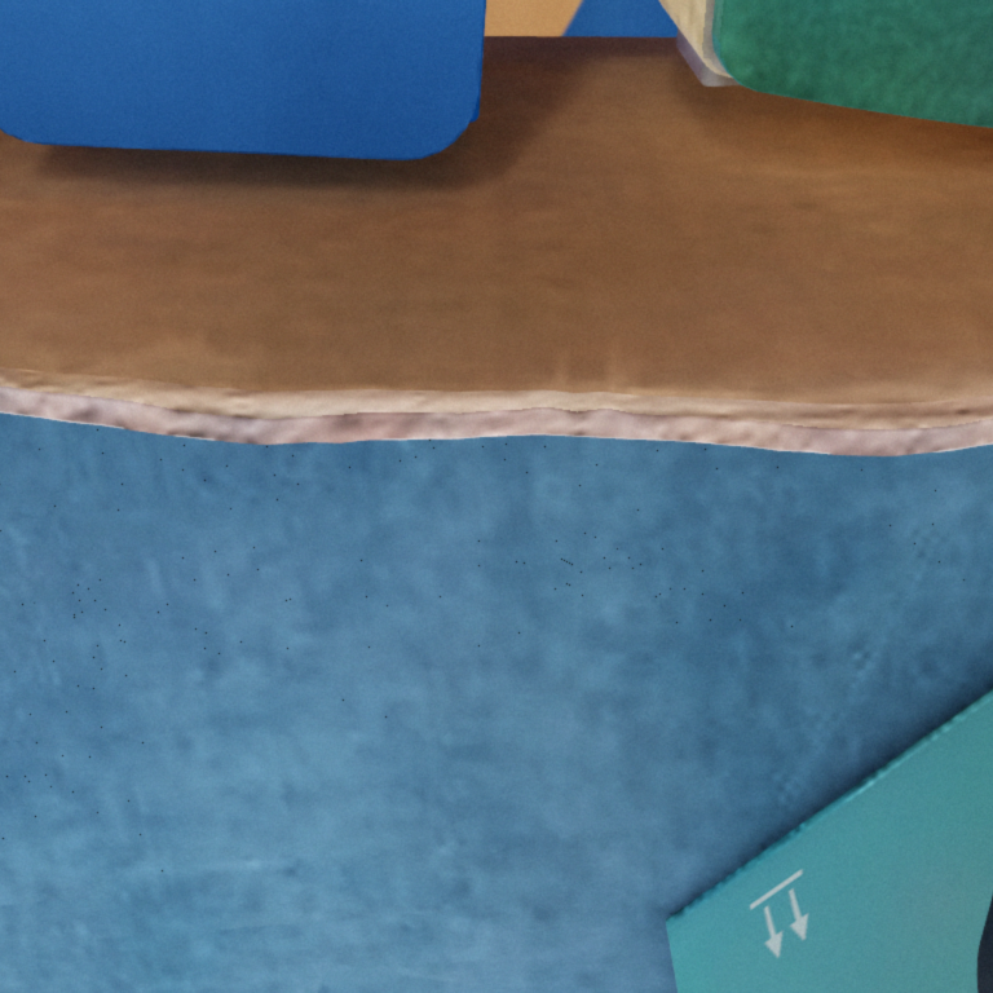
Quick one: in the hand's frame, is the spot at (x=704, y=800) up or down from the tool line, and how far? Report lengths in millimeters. Move 193 mm down.
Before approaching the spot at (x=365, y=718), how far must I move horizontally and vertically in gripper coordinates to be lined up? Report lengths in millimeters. Go 24 mm left and 162 mm down.
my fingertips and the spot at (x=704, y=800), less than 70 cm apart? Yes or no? Yes
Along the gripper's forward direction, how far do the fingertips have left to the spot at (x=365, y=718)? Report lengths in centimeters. 21.6 cm ahead.
